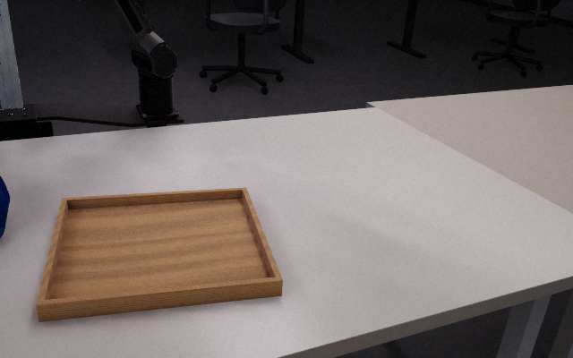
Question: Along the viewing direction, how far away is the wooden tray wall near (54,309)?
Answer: 63.3 cm

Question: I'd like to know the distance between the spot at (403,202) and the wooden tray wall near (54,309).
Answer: 58.5 cm

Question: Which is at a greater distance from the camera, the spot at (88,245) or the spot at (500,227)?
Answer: the spot at (500,227)

